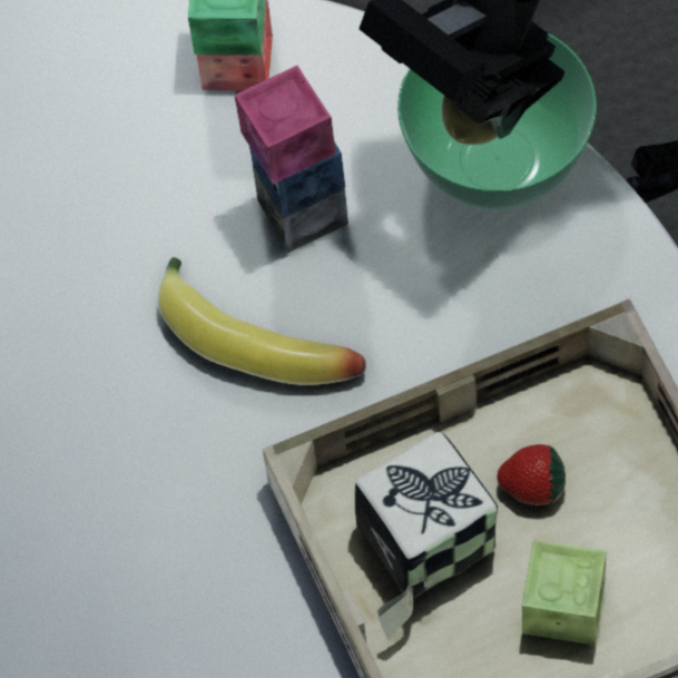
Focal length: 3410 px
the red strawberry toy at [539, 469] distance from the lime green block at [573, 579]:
0.10 m
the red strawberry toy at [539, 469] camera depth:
2.50 m
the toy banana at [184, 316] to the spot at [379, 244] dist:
0.17 m
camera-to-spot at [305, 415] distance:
2.58 m
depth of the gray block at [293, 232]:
2.62 m
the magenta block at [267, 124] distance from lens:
2.51 m
